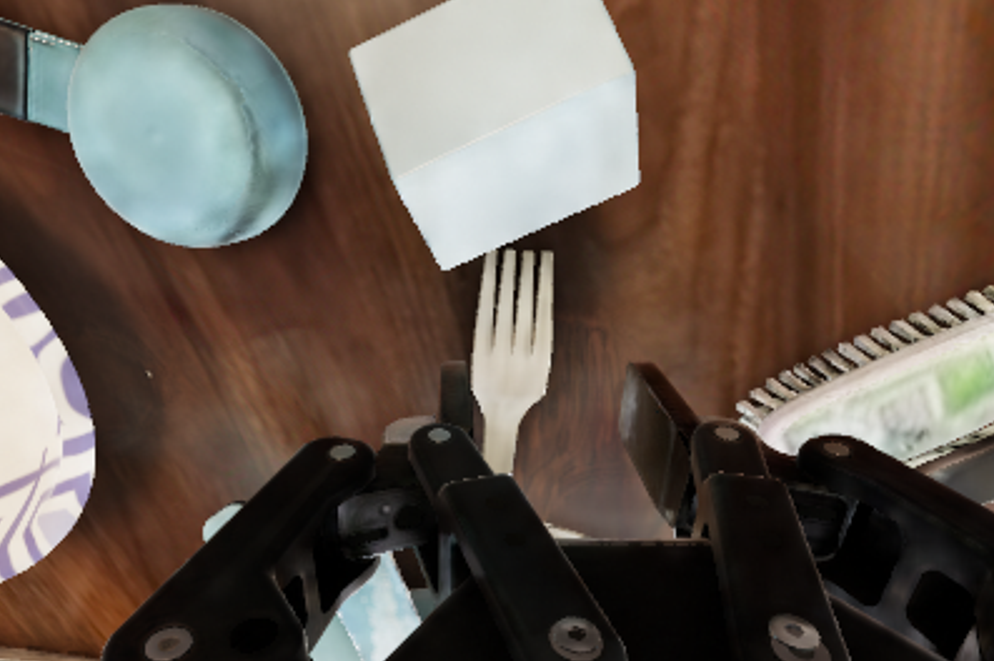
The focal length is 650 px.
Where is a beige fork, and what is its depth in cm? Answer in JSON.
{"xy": [499, 391], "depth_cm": 21.9}
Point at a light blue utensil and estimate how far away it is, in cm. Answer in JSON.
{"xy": [231, 123], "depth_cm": 16.0}
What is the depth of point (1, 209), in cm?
19.9
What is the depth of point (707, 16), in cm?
18.3
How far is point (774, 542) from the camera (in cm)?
9.0
